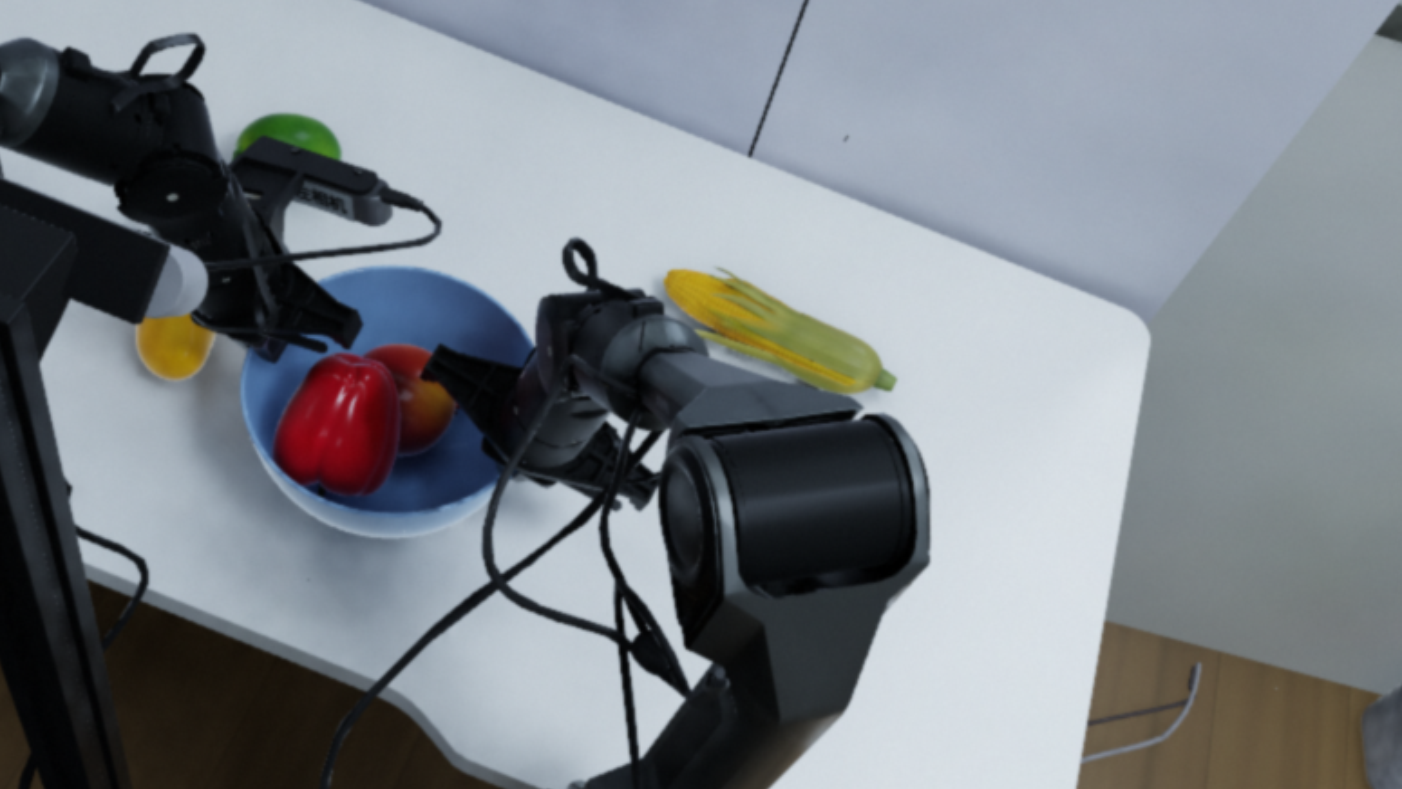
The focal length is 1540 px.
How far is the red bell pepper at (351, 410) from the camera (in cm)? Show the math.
Real size ≈ 8.6 cm
Edge pixels: (316, 482), (376, 362)
Size in pixels = √((376 − 316)² + (482 − 362)²) = 134 px
Depth = focal length × real size / size in pixels = 1540 × 8.6 / 134 = 98.8 cm
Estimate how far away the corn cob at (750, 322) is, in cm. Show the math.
Real size ≈ 19.3 cm
Edge pixels: (664, 278), (879, 388)
Size in pixels = √((879 − 664)² + (388 − 278)²) = 242 px
Depth = focal length × real size / size in pixels = 1540 × 19.3 / 242 = 122.8 cm
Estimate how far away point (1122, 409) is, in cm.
130.3
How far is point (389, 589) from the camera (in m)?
1.056
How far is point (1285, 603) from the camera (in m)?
1.959
